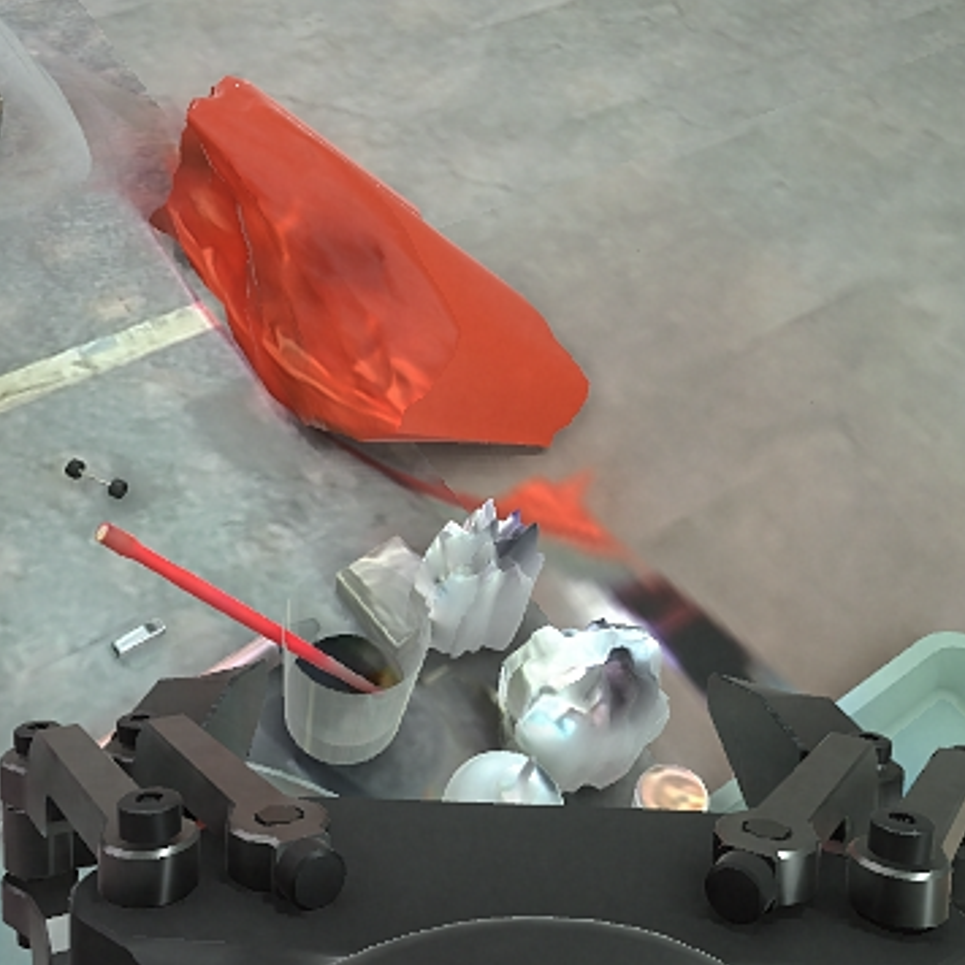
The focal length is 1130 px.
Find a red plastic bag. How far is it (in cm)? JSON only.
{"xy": [432, 359], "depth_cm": 54.6}
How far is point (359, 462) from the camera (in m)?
0.561
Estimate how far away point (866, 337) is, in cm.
67.4
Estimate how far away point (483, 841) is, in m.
0.129
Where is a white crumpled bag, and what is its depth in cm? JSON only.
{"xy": [589, 692], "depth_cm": 44.5}
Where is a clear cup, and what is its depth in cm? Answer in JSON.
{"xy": [329, 649], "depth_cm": 47.7}
